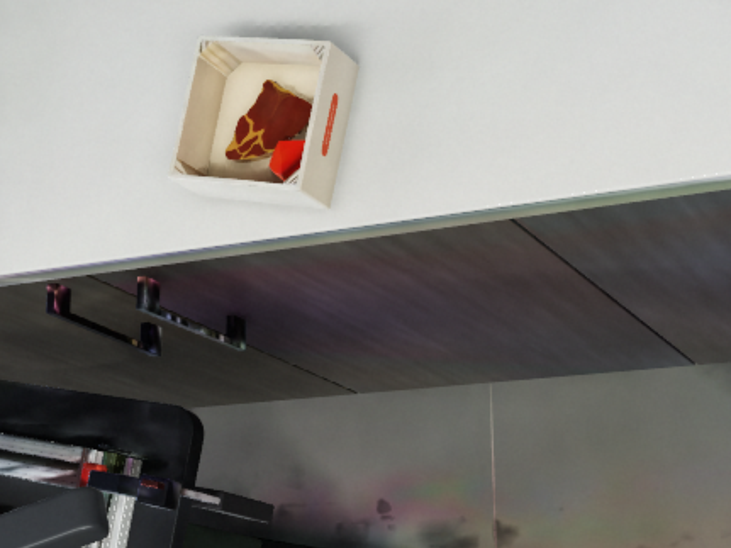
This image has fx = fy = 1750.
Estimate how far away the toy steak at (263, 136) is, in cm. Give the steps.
True size ≈ 7.5 cm
Edge pixels: (245, 162), (294, 93)
Size in the image = √((294 - 245)² + (162 - 93)²) = 85 px
Depth = focal length × true size / size in the image = 1750 × 7.5 / 85 = 154.4 cm
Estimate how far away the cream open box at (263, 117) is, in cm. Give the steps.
True size ≈ 14.5 cm
Edge pixels: (247, 201), (279, 39)
Size in the image = √((279 - 247)² + (201 - 39)²) = 165 px
Depth = focal length × true size / size in the image = 1750 × 14.5 / 165 = 153.8 cm
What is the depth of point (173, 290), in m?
1.789
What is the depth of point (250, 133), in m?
1.560
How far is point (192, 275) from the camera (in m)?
1.728
